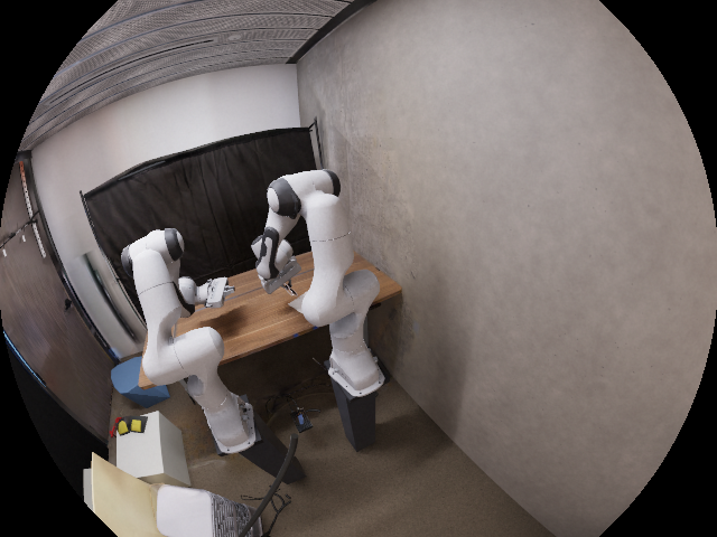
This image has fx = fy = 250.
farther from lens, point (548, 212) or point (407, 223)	Point (407, 223).
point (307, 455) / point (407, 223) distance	1538 mm.
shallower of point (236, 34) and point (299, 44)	Point (236, 34).
